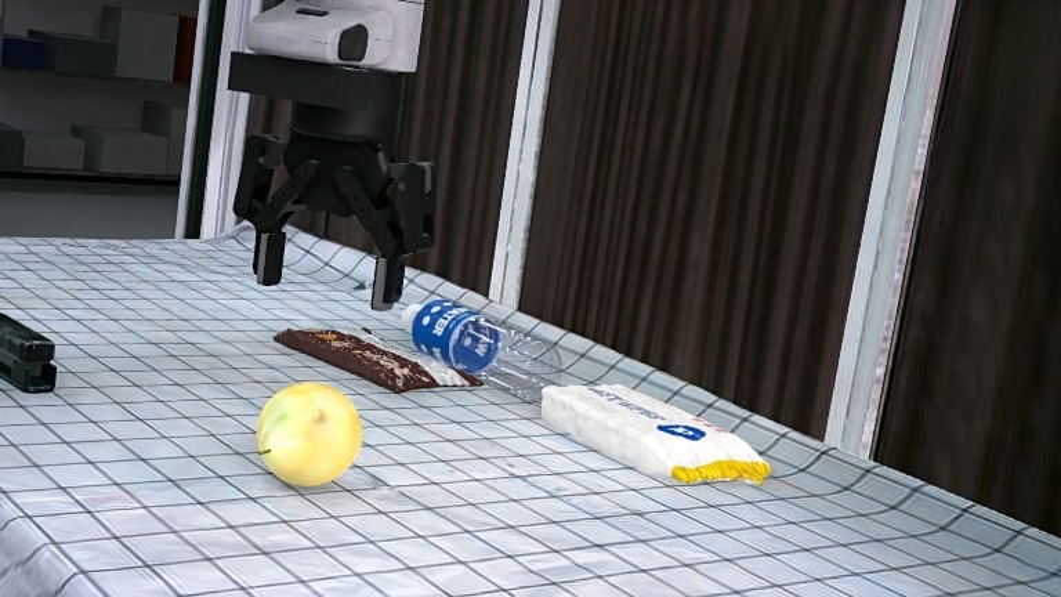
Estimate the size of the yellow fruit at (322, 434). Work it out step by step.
True span ≈ 7.3 cm
Endpoints: (256, 434), (361, 434)
Span in the image = 361 − 256 = 105 px
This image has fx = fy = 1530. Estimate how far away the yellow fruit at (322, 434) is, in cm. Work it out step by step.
Distance = focal length × true span ÷ span in the image = 1530 × 7.3 ÷ 105 = 106.4 cm
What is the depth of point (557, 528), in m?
1.07
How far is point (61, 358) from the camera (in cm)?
133.9
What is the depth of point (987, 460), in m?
1.36
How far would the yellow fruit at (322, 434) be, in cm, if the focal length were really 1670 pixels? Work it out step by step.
Distance = focal length × true span ÷ span in the image = 1670 × 7.3 ÷ 105 = 116.1 cm
